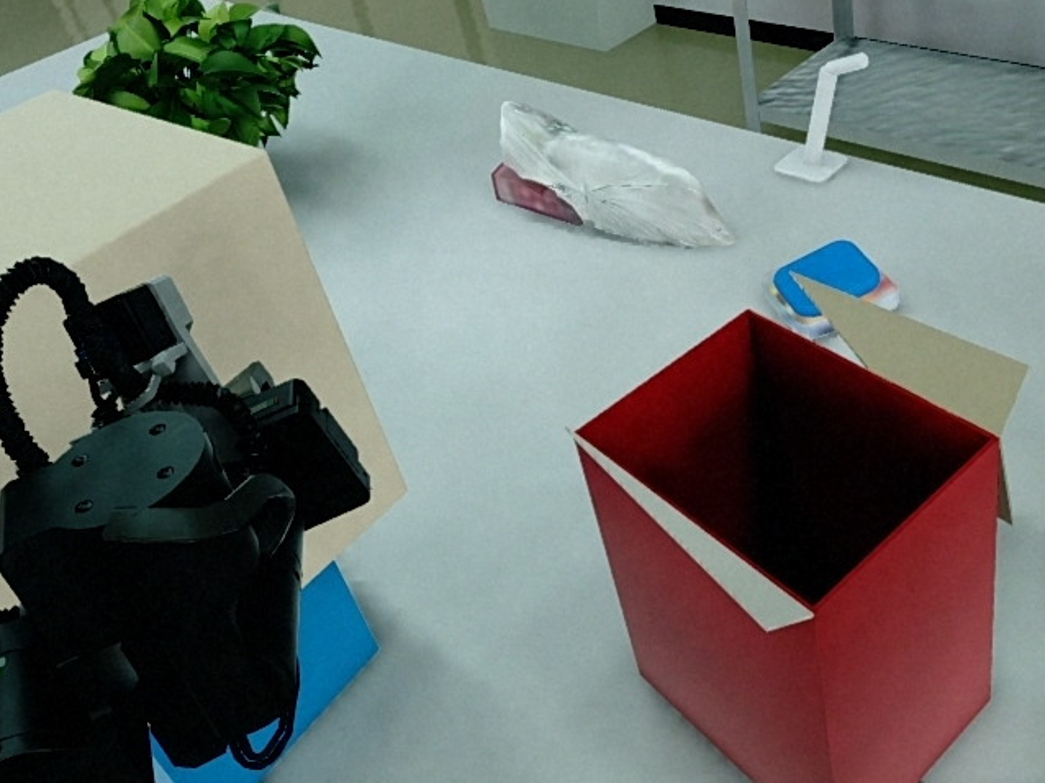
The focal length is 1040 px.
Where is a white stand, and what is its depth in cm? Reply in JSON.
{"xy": [805, 164], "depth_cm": 136.7}
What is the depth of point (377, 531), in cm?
96.8
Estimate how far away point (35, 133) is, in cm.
71.4
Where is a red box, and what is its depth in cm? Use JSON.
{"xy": [844, 631], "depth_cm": 54.4}
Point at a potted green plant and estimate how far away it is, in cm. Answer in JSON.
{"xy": [151, 54], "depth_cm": 142.6}
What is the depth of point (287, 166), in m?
1.66
